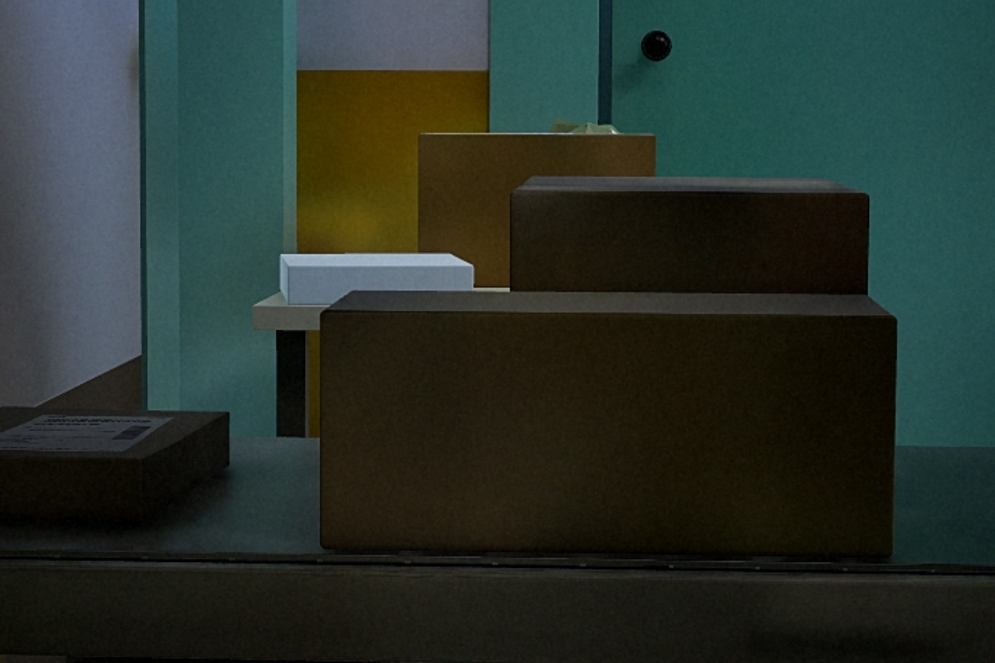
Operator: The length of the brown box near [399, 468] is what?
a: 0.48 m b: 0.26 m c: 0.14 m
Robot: b
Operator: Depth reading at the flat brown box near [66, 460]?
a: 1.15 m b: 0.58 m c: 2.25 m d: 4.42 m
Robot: a
